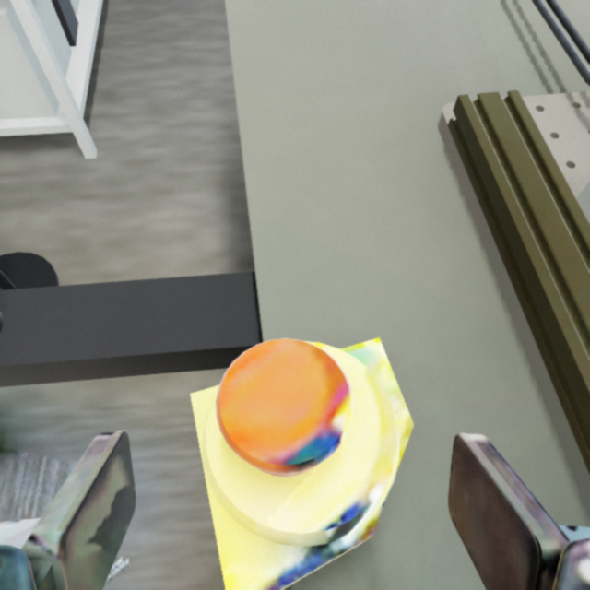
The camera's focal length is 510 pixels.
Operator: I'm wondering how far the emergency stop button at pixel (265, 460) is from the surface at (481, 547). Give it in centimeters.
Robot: around 6.0 cm
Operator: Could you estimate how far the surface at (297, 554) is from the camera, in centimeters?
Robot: around 16.5 cm
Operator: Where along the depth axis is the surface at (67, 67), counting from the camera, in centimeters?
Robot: around 147.5 cm
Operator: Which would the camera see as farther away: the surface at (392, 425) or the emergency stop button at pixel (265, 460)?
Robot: the surface at (392, 425)
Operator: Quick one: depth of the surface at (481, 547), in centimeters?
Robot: around 9.9 cm
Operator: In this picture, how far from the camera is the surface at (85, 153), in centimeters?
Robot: around 143.1 cm
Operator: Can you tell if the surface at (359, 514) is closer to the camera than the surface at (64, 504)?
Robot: no
